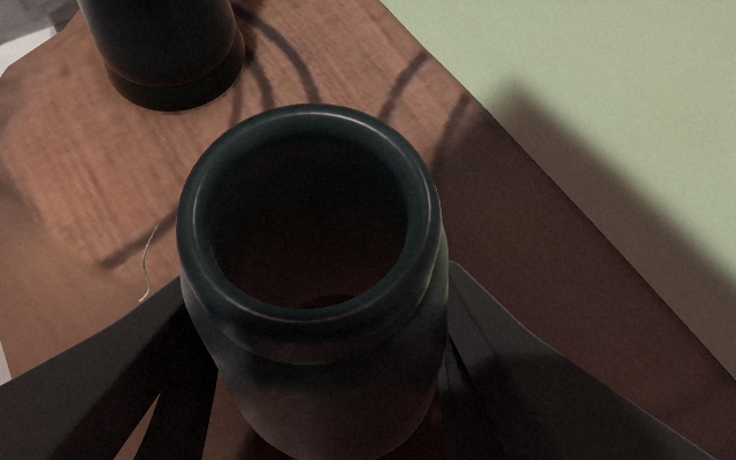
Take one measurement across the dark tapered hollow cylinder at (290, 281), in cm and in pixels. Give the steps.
Actual span ≈ 3.3 cm
Endpoints: (180, 281), (448, 281)
Span in pixels = 448 - 180 = 268 px
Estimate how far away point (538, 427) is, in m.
0.061
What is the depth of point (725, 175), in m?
0.193
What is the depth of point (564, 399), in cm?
6.6
